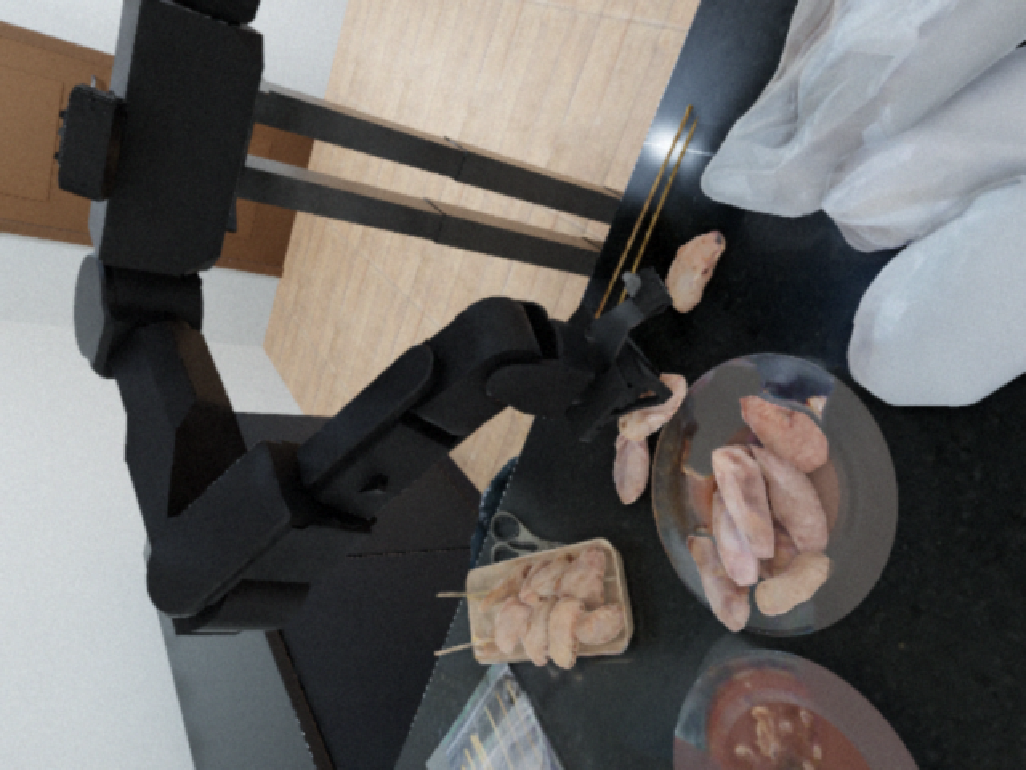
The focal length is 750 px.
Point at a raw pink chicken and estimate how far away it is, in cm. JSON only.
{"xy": [797, 443], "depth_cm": 61.4}
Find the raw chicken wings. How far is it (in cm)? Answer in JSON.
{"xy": [533, 628], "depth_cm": 83.1}
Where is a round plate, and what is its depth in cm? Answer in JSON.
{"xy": [852, 441], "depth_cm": 57.3}
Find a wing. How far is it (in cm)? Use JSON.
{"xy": [648, 417], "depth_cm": 68.4}
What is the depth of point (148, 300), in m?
0.806
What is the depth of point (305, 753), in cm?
138.2
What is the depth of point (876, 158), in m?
0.536
